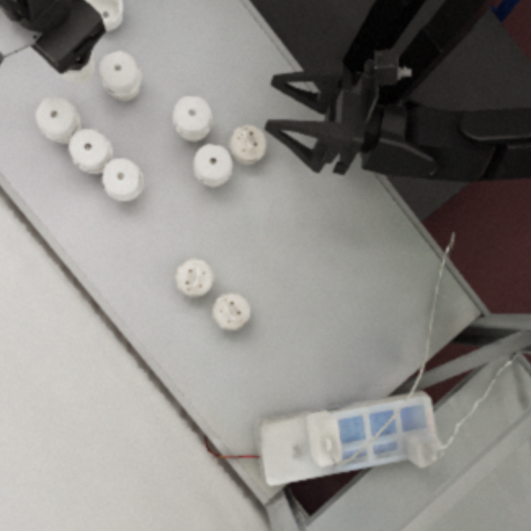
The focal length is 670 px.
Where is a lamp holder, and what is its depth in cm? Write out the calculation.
Pixel: (110, 182)
Edge pixels: (123, 158), (123, 200)
Size in pixels = 200 − 158 = 42 px
True size ≈ 5.1 cm
Distance from the camera = focal length × true size ÷ size in pixels = 670 × 5.1 ÷ 42 = 81.4 cm
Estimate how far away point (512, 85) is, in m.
1.47
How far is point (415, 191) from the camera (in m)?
1.43
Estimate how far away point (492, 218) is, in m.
1.72
